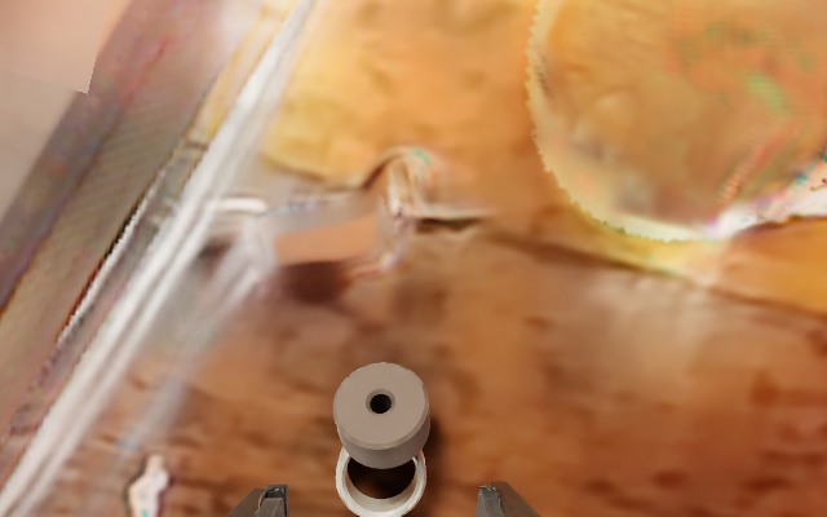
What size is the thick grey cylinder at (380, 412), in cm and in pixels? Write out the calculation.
Actual span ≈ 1.9 cm
Edges: (377, 363), (385, 468)
Apparent span = √((385 - 377)² + (468 - 363)²) = 105 px
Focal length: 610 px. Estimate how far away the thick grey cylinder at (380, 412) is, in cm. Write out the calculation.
Depth = focal length × actual span / apparent span = 610 × 1.9 / 105 = 11.0 cm
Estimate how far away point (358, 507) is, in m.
0.12
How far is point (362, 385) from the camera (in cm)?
11.4
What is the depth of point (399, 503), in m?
0.12
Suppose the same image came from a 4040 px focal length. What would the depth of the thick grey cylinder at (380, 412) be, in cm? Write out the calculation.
Depth = focal length × actual span / apparent span = 4040 × 1.9 / 105 = 73.1 cm
